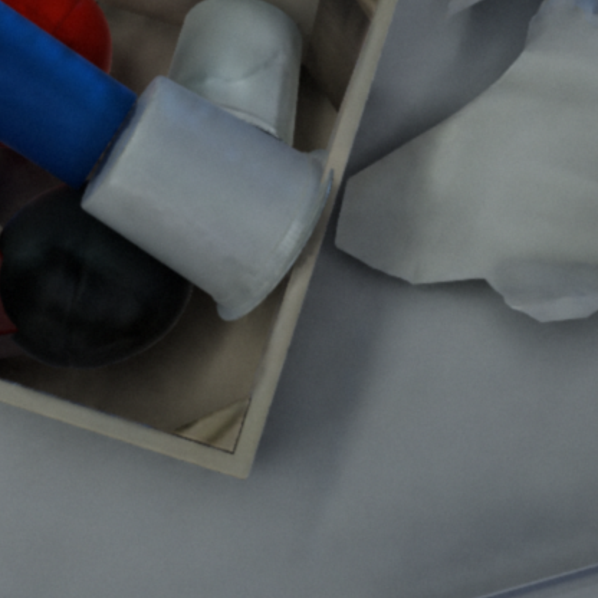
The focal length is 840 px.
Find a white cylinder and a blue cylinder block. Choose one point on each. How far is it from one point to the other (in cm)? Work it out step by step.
White cylinder: pixel (263, 216), depth ≈ 19.2 cm
Blue cylinder block: pixel (46, 120), depth ≈ 20.1 cm
Offset across the image ≈ 5.7 cm
Depth offset = 20.1 − 19.2 = 0.9 cm
Total distance = √(offset across the image² + depth offset²) = √(5.7² + 0.9²) = 5.8 cm
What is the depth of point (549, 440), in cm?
25.5
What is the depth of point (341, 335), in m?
0.26
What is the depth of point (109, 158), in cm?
20.1
